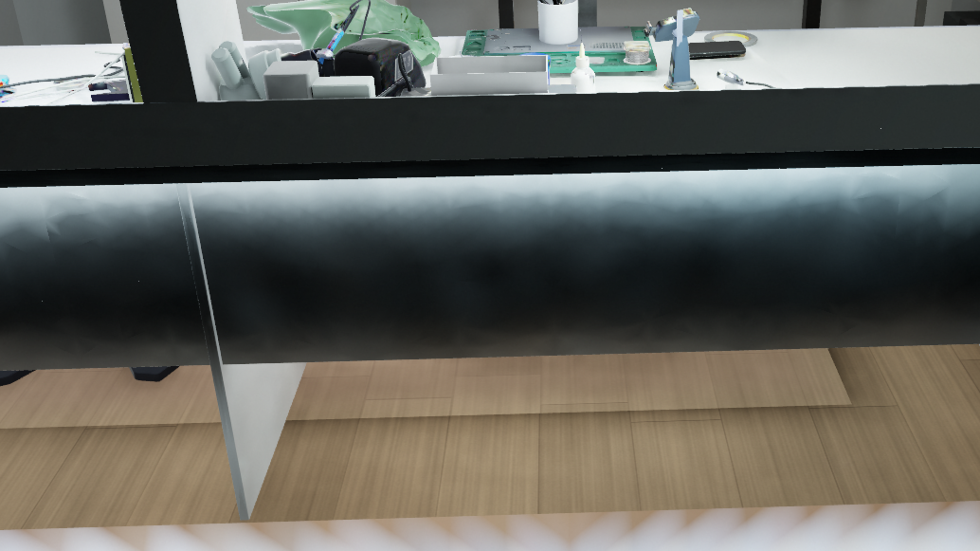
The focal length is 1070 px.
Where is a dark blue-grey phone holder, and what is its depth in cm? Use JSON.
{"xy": [677, 24], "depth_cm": 201.7}
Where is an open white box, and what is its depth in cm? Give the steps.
Location: (452, 71)
Endpoints: (430, 76), (547, 74)
Size in the image = √((547 − 430)² + (76 − 74)²) = 117 px
Actual size ≈ 18.9 cm
Distance = focal length × actual size ÷ size in the image = 1070 × 18.9 ÷ 117 = 172.8 cm
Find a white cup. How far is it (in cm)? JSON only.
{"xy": [565, 29], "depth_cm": 225.5}
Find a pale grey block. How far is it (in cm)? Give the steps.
Location: (326, 90)
Endpoints: (311, 87), (374, 86)
Size in the image = √((374 − 311)² + (87 − 86)²) = 63 px
Actual size ≈ 10.0 cm
Distance = focal length × actual size ÷ size in the image = 1070 × 10.0 ÷ 63 = 169.8 cm
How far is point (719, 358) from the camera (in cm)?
257.4
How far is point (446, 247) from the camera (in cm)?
185.8
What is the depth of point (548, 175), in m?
1.805
